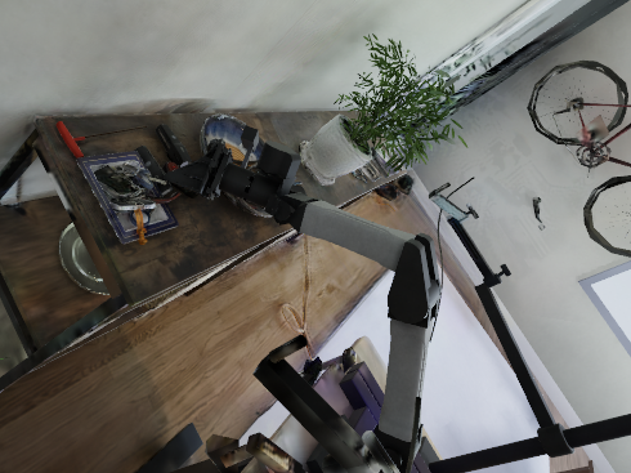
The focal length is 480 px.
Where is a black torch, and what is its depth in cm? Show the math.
Position in the image: (157, 173)
Opposite edges: (140, 146), (168, 191)
Span in pixels = sqrt((168 - 140)^2 + (191 - 146)^2) = 53 px
Real span: about 10.4 cm
Depth = focal length * real span / span in pixels = 480 * 10.4 / 53 = 94.2 cm
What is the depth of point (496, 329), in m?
1.07
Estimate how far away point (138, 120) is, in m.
1.00
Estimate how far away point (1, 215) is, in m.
1.04
